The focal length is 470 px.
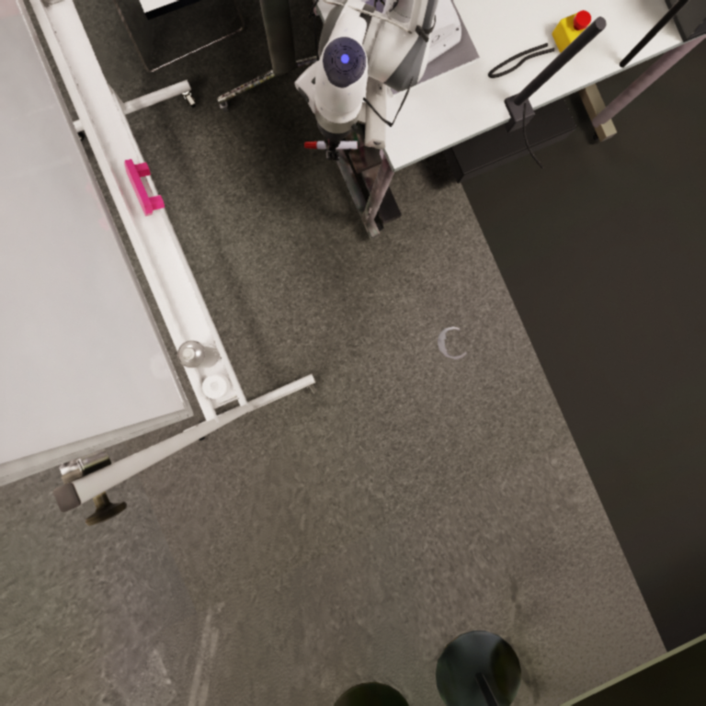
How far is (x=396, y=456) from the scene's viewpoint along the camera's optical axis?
195.6cm

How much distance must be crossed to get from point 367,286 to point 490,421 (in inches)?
30.11

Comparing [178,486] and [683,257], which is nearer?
[178,486]

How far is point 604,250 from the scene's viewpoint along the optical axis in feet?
6.651

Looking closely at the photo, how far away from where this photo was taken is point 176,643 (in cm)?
189.0

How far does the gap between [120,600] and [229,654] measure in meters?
0.483

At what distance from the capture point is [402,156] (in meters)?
1.235

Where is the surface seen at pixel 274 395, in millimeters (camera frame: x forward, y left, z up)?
(1838, 305, -166)

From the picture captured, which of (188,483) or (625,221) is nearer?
(188,483)

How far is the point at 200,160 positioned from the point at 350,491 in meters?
1.501

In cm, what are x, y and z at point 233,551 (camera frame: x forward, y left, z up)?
(191.3, 48.5, -80.1)

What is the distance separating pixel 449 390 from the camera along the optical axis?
77.80 inches

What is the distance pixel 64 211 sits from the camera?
86.7cm

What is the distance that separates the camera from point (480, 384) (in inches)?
78.06

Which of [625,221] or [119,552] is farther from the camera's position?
[625,221]

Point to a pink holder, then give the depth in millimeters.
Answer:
(135, 170), 1226 millimeters

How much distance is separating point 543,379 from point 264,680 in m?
1.678

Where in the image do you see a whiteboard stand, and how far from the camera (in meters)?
[55,320], 0.693 meters

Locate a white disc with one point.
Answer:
[214,381]

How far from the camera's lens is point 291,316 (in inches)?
76.99
